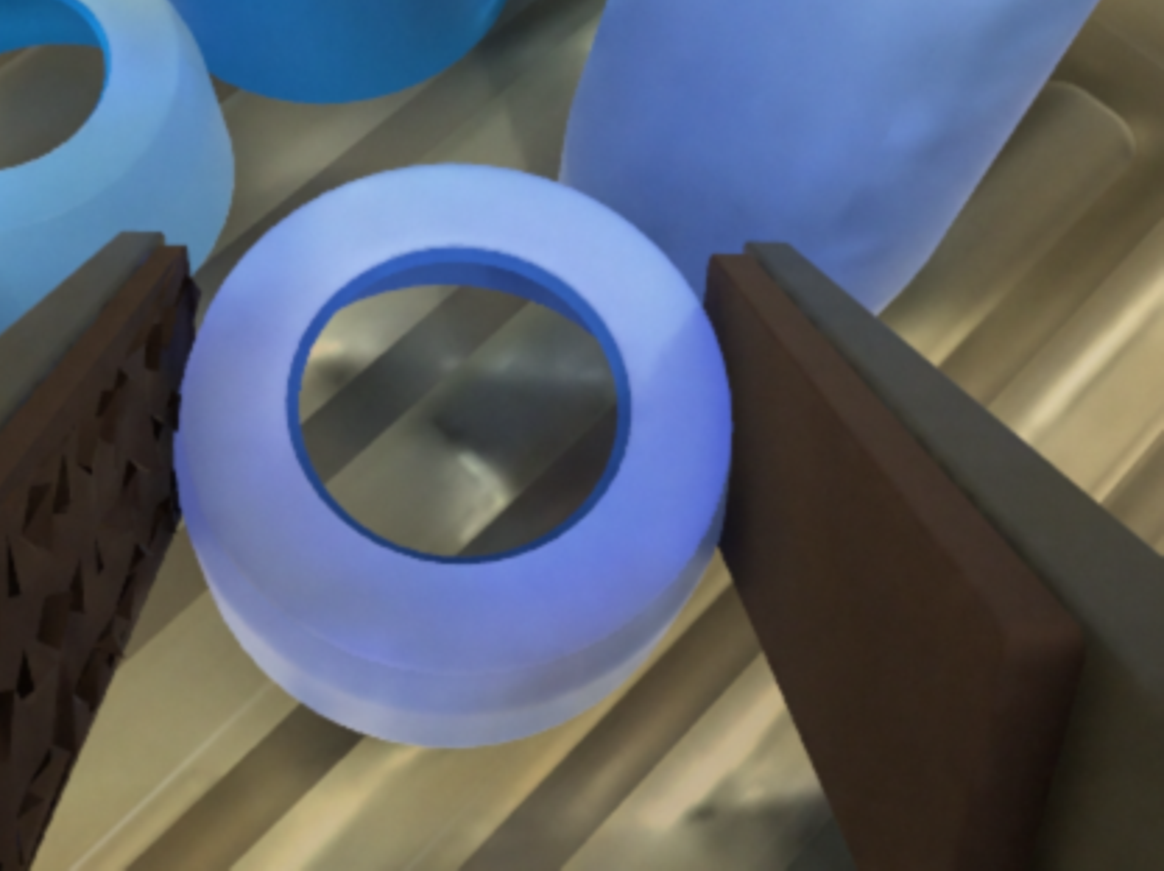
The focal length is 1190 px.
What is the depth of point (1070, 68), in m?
0.15
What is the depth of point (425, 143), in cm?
14.8
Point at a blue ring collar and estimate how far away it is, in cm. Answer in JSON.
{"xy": [367, 609], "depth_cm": 7.8}
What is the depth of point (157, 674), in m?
0.12
